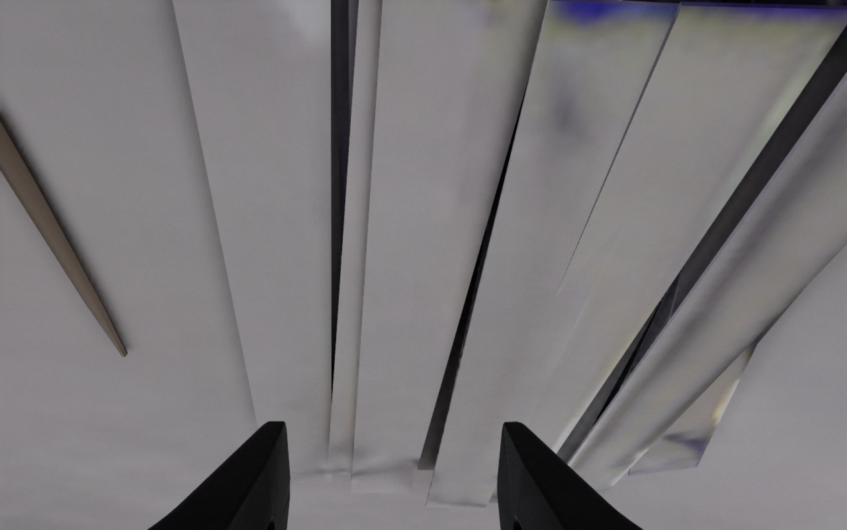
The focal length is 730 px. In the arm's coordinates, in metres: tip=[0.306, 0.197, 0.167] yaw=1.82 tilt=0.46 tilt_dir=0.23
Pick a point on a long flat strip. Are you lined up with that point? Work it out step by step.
Long flat strip: at (807, 226)
Going straight down, the gripper lands at: (397, 138)
Gap right in the image ≈ 0.094 m
Gap up in the image ≈ -0.015 m
Image right, in the arm's axes = (cos(yaw), sin(yaw)) = (cos(1.82), sin(1.82)) = (-0.247, 0.969)
Image up, in the arm's axes = (-sin(yaw), cos(yaw)) = (-0.969, -0.247)
Move = gap right · image right + gap up · image up = 0.094 · (-0.247, 0.969) + (-0.015) · (-0.969, -0.247) = (-0.009, 0.095) m
New position = tip + move = (0.306, 0.197) + (-0.009, 0.095) = (0.297, 0.292) m
Distance to move = √((-0.009)² + 0.095²) = 0.095 m
Lined up (within 0.02 m)? 0.095 ≥ 0.02, so no
